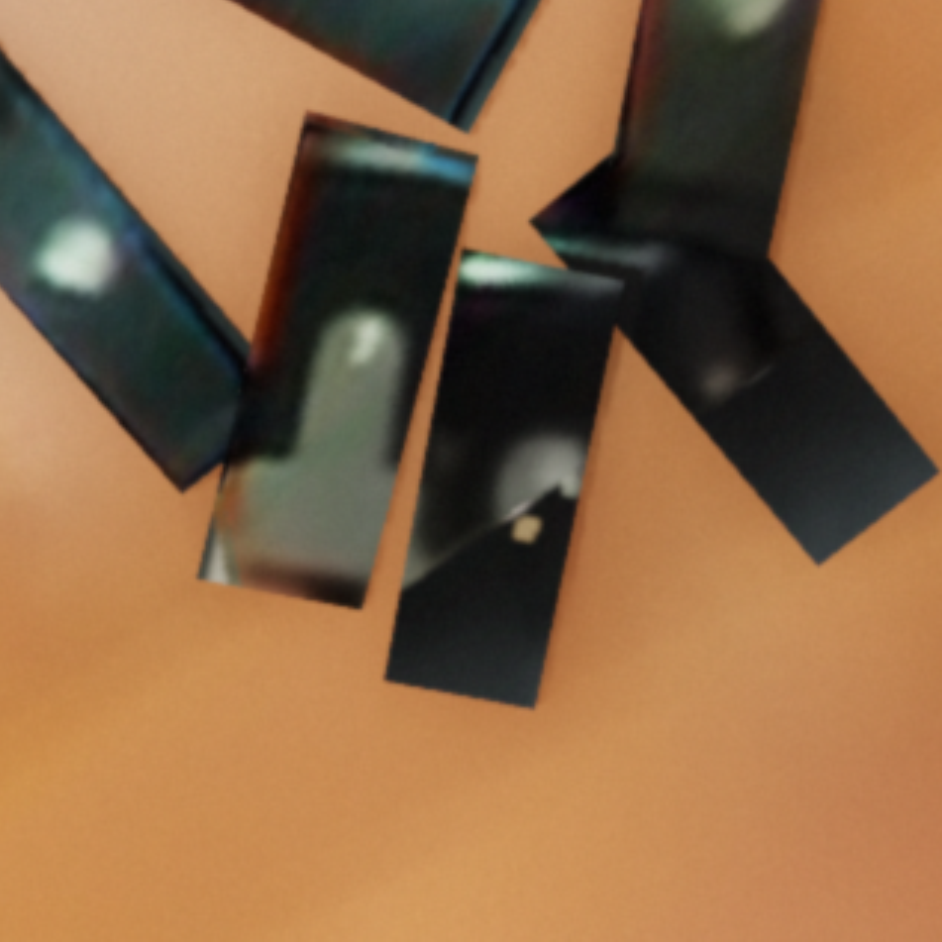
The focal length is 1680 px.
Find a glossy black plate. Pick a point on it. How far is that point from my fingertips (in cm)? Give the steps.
Where the fingertips would meet: pixel (674, 409), depth ≈ 8.1 cm
Glossy black plate: pixel (295, 417), depth ≈ 21.8 cm
Ahead = object depth - fingertip depth = 21.8 - 8.1 = 13.7 cm
Right of the fingertips ≈ -4.9 cm
Down from the fingertips ≈ 0.1 cm
Distance = sqrt(ahead^2 + right^2 + down^2) = sqrt(13.7^2 + (-4.9)^2 + 0.1^2) = 14.6 cm
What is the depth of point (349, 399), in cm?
21.8
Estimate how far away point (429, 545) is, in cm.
22.4
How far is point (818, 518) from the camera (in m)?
0.226
